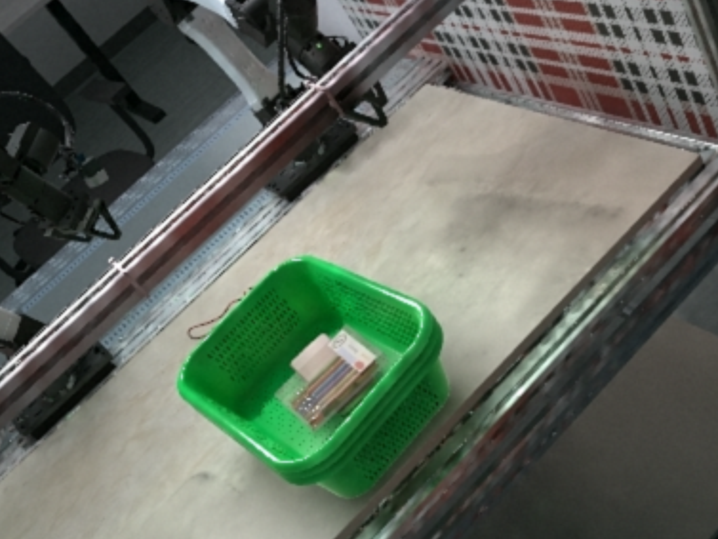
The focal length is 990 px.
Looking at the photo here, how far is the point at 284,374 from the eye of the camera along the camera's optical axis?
143.6cm

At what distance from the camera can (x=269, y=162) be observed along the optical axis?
0.970 metres

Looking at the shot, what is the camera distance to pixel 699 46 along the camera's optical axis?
1.248m

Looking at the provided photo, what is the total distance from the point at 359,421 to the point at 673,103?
0.690m

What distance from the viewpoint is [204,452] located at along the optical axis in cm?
146.2

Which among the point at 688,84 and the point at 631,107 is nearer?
the point at 688,84

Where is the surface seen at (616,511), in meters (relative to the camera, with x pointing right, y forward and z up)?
(0.456, 1.718, -0.429)

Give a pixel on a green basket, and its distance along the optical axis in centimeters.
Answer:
[359, 429], 114.3 centimeters

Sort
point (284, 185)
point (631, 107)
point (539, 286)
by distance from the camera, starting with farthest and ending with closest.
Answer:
point (284, 185)
point (631, 107)
point (539, 286)

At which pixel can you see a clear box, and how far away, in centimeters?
(341,351), 133.6 centimeters

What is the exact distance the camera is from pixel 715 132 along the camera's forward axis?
1408 mm

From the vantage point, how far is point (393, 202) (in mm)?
1668

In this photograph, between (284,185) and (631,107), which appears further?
(284,185)

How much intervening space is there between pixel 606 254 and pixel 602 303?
0.078 metres

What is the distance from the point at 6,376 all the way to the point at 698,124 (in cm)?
100.6

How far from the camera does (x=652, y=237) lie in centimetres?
129.6

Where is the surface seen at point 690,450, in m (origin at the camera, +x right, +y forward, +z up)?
(0.591, 1.723, -0.322)

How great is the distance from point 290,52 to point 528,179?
0.401 metres

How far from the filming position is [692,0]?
1209 millimetres
